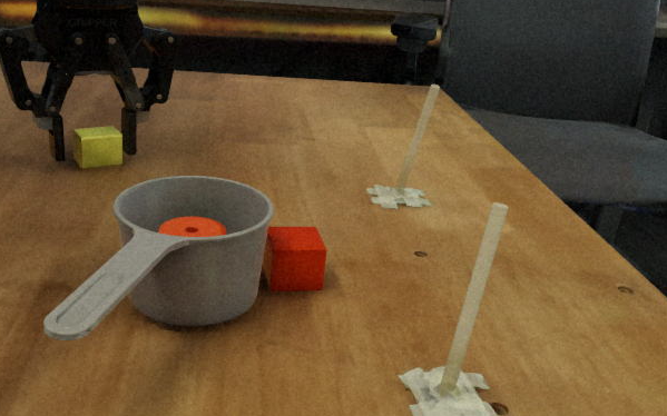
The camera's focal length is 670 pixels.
Q1. How far does the camera sit from the yellow block located at 101,151? Tell me briefly.
A1. That's 0.553 m.

Q2. Tell me the distance from the camera to the white peg located at 454,397. Tell me briefly.
A2. It's about 0.323 m away.

Q3. Depth to the grey container located at 188,279, please. Tell me briefly.
A3. The grey container located at 188,279 sits about 0.341 m away.

Q4. Need to know if the spot at pixel 160,188 is further from the camera than the spot at pixel 300,374. True or false?
A4. True

Q5. How far away from the viewer does the spot at pixel 354,376 sit? Tell me briefly.
A5. It's roughly 0.338 m from the lens.

